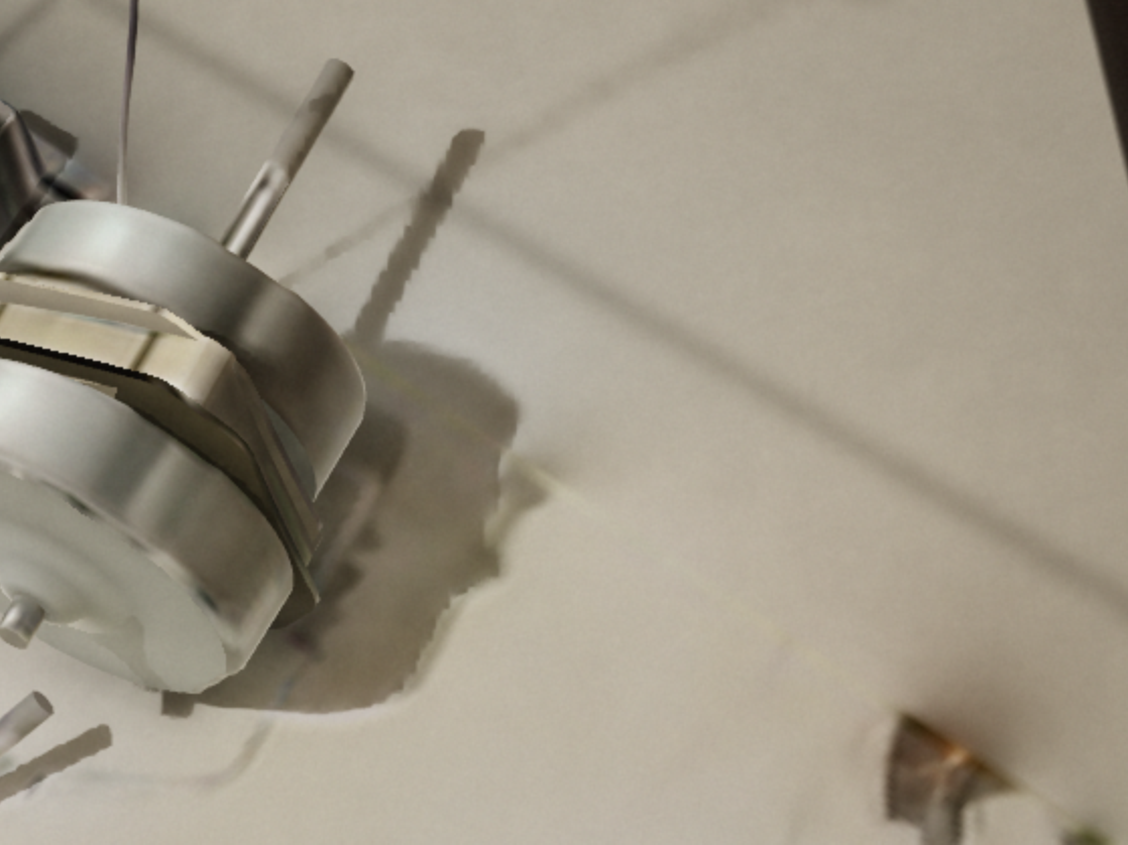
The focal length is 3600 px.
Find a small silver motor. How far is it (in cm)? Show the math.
Position in the image: (176, 450)
Endpoints: (64, 202), (229, 675)
Size in pixels = √((229 - 64)² + (675 - 202)²) = 501 px
Real size ≈ 11.0 cm
Depth = focal length · real size / size in pixels = 3600 · 11.0 / 501 = 79.0 cm
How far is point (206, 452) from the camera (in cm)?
76.1
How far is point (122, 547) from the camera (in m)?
0.750
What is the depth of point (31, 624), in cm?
77.2
